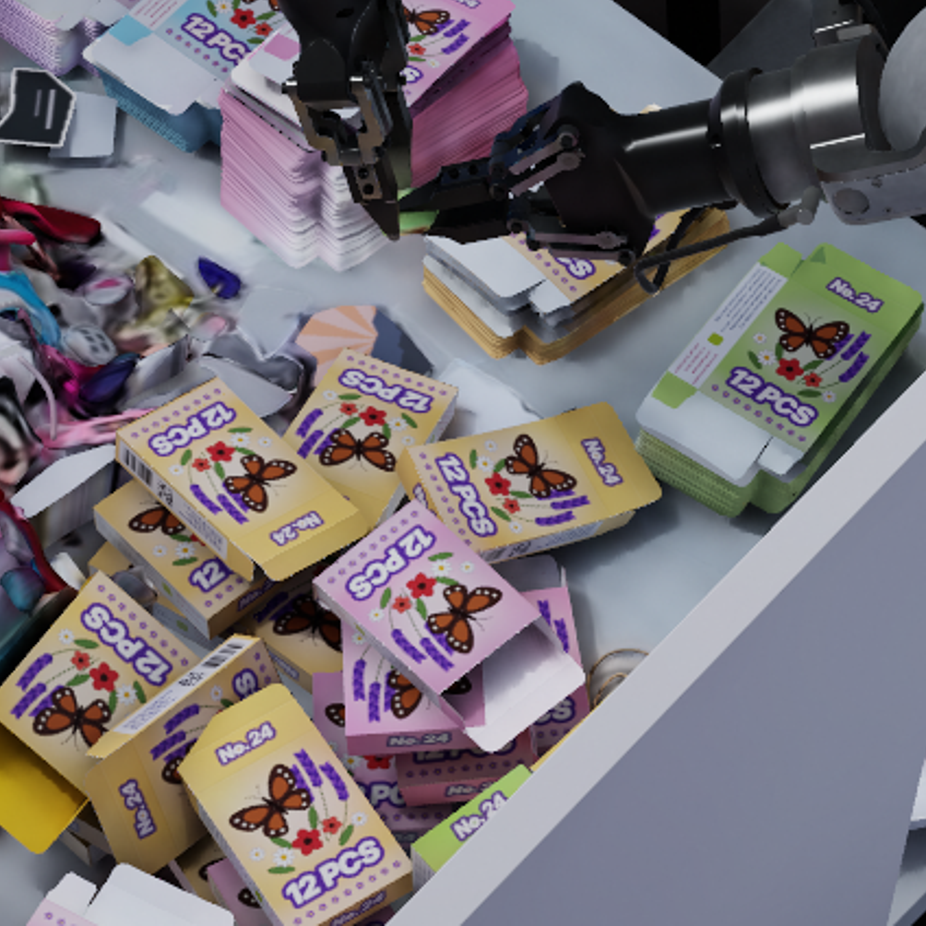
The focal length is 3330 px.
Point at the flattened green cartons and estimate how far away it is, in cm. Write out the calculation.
Location: (778, 335)
Opposite edges: (716, 309), (841, 406)
Size in the image = sqrt((841 - 716)**2 + (406 - 309)**2) = 158 px
Real size ~ 8.5 cm
Distance from the camera = focal length * real size / size in the image = 3330 * 8.5 / 158 = 179.1 cm
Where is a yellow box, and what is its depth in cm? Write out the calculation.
Location: (488, 483)
Opposite edges: (516, 426), (544, 550)
Size in the image = sqrt((544 - 516)**2 + (550 - 426)**2) = 127 px
Real size ~ 6.8 cm
Distance from the camera = focal length * real size / size in the image = 3330 * 6.8 / 127 = 178.3 cm
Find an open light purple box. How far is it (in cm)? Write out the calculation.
Location: (398, 592)
Opposite edges: (358, 542), (545, 713)
Size in the image = sqrt((545 - 358)**2 + (713 - 542)**2) = 253 px
Real size ~ 12.2 cm
Distance from the camera = focal length * real size / size in the image = 3330 * 12.2 / 253 = 160.6 cm
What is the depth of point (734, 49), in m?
2.54
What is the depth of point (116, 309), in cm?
176.1
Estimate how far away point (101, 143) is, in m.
1.82
